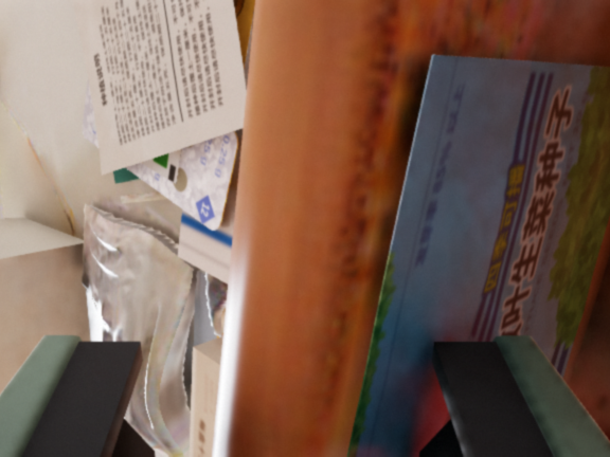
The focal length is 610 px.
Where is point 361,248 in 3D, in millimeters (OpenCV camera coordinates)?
(6, 2, 60)

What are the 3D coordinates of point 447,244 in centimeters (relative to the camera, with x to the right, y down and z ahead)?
(1.6, 0.2, 6.9)

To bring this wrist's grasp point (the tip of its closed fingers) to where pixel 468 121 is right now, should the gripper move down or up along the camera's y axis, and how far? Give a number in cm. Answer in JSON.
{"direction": "up", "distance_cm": 3.4}

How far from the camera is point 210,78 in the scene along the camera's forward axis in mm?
209

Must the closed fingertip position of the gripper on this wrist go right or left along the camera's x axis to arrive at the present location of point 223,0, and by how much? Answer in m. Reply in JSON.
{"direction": "left", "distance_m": 0.024}

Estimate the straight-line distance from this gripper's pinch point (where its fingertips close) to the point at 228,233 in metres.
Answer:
0.15

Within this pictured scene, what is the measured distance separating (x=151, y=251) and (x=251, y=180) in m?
0.23

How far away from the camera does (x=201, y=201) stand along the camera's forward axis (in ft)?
0.75

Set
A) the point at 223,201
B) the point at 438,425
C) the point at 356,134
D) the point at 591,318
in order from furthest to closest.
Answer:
1. the point at 223,201
2. the point at 591,318
3. the point at 438,425
4. the point at 356,134

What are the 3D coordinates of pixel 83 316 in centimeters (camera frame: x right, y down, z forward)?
(-12.7, 5.1, 34.6)

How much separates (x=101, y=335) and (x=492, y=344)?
281 mm

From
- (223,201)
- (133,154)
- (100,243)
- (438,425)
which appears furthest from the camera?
(100,243)

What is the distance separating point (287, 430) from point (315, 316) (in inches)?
0.54

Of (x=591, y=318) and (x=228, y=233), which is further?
(x=228, y=233)

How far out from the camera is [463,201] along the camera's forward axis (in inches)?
2.69

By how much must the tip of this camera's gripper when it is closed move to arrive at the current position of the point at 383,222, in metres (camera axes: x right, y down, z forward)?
(0.010, -0.024, -0.017)

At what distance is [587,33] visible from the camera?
0.285 feet

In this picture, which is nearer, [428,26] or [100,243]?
[428,26]

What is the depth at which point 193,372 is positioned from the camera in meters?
0.24

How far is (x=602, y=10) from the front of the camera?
0.290ft

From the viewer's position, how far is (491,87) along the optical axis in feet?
0.22

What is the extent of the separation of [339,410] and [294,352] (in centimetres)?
1.0

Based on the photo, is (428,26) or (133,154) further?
(133,154)

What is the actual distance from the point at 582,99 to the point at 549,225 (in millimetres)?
19

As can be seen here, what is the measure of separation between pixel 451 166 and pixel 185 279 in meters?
0.22

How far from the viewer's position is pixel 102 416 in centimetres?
6.3

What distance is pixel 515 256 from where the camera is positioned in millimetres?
87
